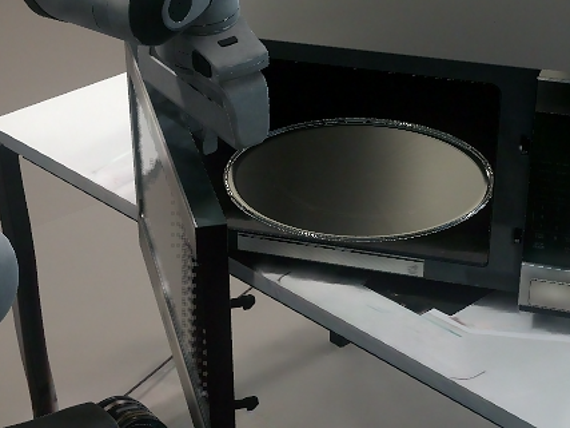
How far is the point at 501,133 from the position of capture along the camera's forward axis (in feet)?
6.00

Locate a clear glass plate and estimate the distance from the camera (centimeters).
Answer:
(402,171), 215.9 centimeters

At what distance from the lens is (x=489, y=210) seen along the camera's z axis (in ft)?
6.71

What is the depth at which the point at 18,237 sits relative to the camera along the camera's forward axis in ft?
8.20

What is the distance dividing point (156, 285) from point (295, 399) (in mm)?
1236

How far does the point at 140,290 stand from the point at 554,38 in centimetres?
173.8

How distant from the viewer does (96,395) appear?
10.114 ft

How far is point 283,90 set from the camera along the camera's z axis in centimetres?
237.6

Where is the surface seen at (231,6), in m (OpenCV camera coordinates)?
(-0.053, -0.208, 1.545)

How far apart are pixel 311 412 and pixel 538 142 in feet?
4.41

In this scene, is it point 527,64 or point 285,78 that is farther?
point 285,78

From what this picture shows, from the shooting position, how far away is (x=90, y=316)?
333.9cm

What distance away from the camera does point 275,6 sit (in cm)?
196.7

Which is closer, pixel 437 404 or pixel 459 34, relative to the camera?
pixel 459 34

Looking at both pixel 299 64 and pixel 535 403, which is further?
pixel 299 64

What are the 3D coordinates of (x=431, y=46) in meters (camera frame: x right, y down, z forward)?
(0.175, -0.200, 1.842)

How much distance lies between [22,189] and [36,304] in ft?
0.72

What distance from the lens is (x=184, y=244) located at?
1.59 metres
